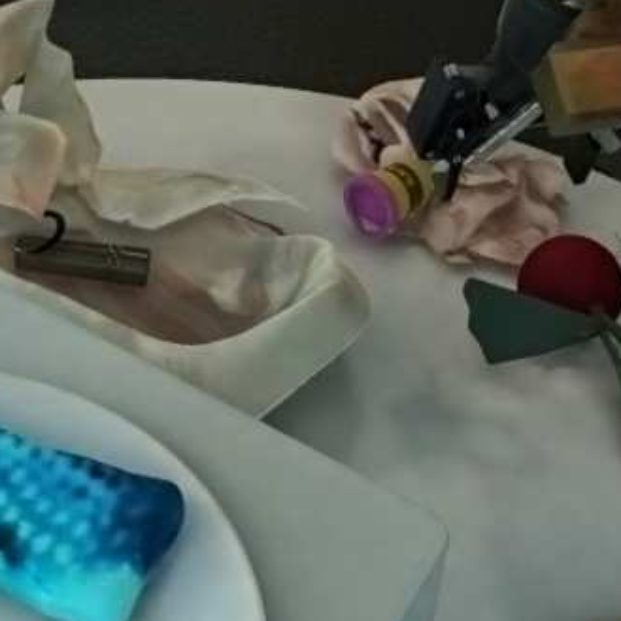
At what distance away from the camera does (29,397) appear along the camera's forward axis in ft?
1.304

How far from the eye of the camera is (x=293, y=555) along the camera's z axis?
0.373m

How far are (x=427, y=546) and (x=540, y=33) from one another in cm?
30.3

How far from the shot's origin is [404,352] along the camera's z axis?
2.408 ft

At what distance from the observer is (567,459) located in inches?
26.57

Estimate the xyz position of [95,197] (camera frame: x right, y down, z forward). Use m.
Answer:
(-0.155, -0.082, 0.774)

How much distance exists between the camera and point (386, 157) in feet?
2.821

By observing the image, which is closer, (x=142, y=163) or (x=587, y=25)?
(x=587, y=25)

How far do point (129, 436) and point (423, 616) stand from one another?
0.412ft

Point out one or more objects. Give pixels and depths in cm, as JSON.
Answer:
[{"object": "yellow container", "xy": [412, 176], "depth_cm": 82.3}, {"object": "red toy plant", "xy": [565, 276], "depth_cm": 72.7}]

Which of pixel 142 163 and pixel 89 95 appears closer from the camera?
pixel 142 163

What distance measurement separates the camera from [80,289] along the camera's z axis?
0.722 m

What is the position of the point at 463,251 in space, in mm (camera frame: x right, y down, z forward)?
(118, -45, 834)

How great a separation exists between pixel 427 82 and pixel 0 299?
0.285m

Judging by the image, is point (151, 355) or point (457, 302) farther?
point (457, 302)

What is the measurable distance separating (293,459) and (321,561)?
4.8 centimetres

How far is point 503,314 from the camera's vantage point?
27.89 inches

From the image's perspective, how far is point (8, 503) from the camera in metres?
0.342
